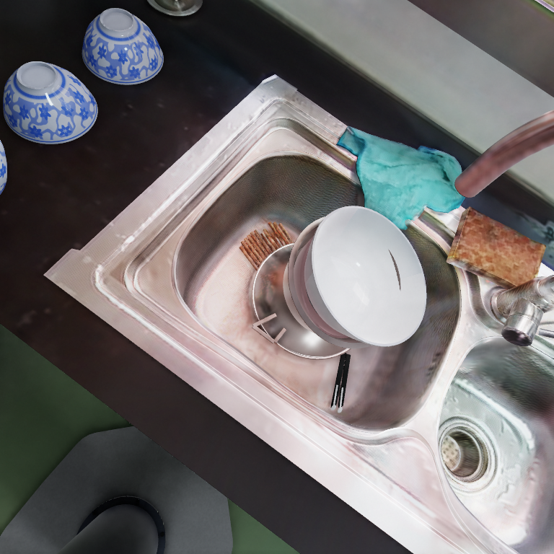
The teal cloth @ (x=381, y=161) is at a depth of 59.1 centimetres.
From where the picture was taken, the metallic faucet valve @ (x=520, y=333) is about 48.0 centimetres away.
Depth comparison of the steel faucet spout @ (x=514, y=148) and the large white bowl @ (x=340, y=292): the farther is the large white bowl.
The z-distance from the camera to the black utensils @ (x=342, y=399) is 63.4 centimetres.
